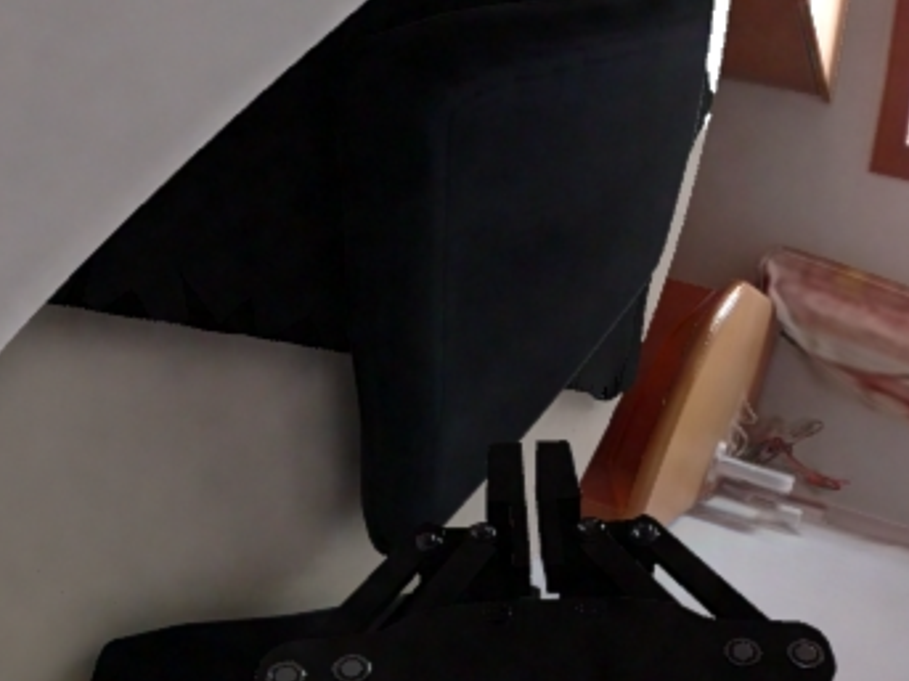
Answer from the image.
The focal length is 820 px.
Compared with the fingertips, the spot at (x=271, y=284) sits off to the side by 6 cm left.
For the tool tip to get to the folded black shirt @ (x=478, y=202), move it 1 cm left, 3 cm up and 8 cm forward.
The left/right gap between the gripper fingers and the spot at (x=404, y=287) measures 3 cm left.
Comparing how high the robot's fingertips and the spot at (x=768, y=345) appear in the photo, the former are lower.
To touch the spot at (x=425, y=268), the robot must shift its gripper 3 cm left, 2 cm up and 6 cm forward.
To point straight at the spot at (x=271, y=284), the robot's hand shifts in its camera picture up.
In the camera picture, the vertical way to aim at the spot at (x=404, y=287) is up.
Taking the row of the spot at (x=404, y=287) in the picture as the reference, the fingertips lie below it.
